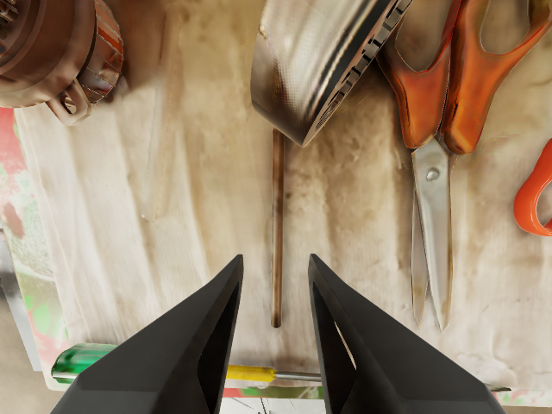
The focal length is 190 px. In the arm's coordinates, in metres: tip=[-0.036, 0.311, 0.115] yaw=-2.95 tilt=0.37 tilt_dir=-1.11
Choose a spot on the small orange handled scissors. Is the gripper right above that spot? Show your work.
Small orange handled scissors: at (527, 196)
Where the gripper would land: (280, 244)
Offset right in the picture ≈ 0.156 m
Offset up in the picture ≈ 0.043 m
Picture right, in the arm's axes = (cos(yaw), sin(yaw)) = (cos(-2.95), sin(-2.95)) = (-0.982, -0.190)
Picture up, in the arm's axes = (-sin(yaw), cos(yaw)) = (0.190, -0.982)
Move = offset right × picture right + offset up × picture up = 0.156 × (-0.982, -0.190) + 0.043 × (0.190, -0.982) = (-0.145, -0.072) m
Target = tip + move = (-0.036, 0.311) + (-0.145, -0.072) = (-0.181, 0.239) m
Length of the move = √((-0.145)² + (-0.072)²) = 0.162 m
Lined up (within 0.02 m)? 0.162 ≥ 0.02, so no
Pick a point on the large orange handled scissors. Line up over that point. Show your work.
Large orange handled scissors: at (416, 112)
Where the gripper would land: (280, 244)
Offset right in the picture ≈ 0.082 m
Offset up in the picture ≈ 0.092 m
Picture right, in the arm's axes = (cos(yaw), sin(yaw)) = (cos(-2.95), sin(-2.95)) = (-0.982, -0.190)
Picture up, in the arm's axes = (-sin(yaw), cos(yaw)) = (0.190, -0.982)
Move = offset right × picture right + offset up × picture up = 0.082 × (-0.982, -0.190) + 0.092 × (0.190, -0.982) = (-0.063, -0.106) m
Target = tip + move = (-0.036, 0.311) + (-0.063, -0.106) = (-0.099, 0.205) m
Length of the move = √((-0.063)² + (-0.106)²) = 0.123 m
Lined up before the move (within 0.02 m)? 0.123 ≥ 0.02, so no
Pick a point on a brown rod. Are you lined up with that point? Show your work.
Brown rod: at (278, 156)
Where the gripper would land: (280, 244)
Offset right in the picture ≈ -0.004 m
Offset up in the picture ≈ 0.064 m
Picture right, in the arm's axes = (cos(yaw), sin(yaw)) = (cos(-2.95), sin(-2.95)) = (-0.982, -0.190)
Picture up, in the arm's axes = (-sin(yaw), cos(yaw)) = (0.190, -0.982)
Move = offset right × picture right + offset up × picture up = -0.004 × (-0.982, -0.190) + 0.064 × (0.190, -0.982) = (0.016, -0.062) m
Target = tip + move = (-0.036, 0.311) + (0.016, -0.062) = (-0.020, 0.249) m
Length of the move = √(0.016² + (-0.062)²) = 0.064 m
Lined up (within 0.02 m)? 0.064 ≥ 0.02, so no
